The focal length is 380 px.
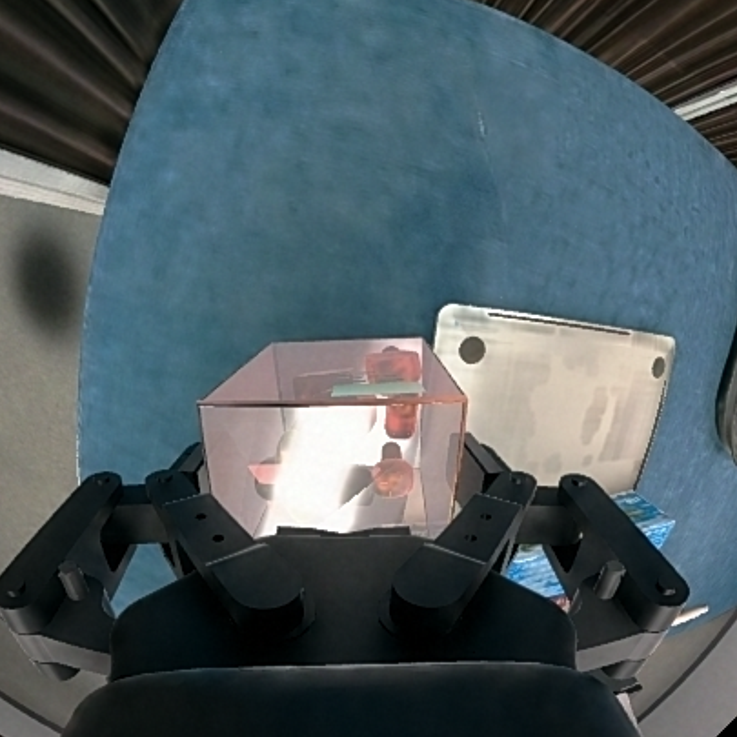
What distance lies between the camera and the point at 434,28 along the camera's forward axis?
0.582 feet

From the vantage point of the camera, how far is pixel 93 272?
0.193 metres

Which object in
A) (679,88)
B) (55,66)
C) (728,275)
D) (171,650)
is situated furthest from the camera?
(679,88)

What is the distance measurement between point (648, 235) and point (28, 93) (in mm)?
467

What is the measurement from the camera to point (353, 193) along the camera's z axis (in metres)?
0.201

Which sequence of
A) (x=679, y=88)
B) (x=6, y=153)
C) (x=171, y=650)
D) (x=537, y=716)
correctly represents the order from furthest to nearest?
(x=679, y=88) → (x=6, y=153) → (x=171, y=650) → (x=537, y=716)

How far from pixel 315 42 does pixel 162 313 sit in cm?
19.7

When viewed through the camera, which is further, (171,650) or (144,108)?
(144,108)

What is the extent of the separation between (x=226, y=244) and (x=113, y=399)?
12.9 cm

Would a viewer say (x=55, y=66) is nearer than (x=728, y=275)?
Yes

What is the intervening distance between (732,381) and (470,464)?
1.103ft

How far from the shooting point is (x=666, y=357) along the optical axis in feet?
0.774

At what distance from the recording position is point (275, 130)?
187 mm

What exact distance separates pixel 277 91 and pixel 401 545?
0.770 feet

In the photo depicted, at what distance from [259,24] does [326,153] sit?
0.109m

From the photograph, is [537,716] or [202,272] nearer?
[537,716]

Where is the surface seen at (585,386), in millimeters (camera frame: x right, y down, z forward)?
(146, 15, 230)

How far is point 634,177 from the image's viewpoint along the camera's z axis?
214mm

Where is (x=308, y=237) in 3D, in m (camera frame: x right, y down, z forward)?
(-0.033, -0.074, 0.204)

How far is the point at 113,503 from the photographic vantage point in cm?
8.2

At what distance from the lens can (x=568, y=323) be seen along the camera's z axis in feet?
0.728

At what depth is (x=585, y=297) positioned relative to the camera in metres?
0.230

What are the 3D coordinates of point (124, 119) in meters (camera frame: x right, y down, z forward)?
(-0.224, -0.230, 0.249)
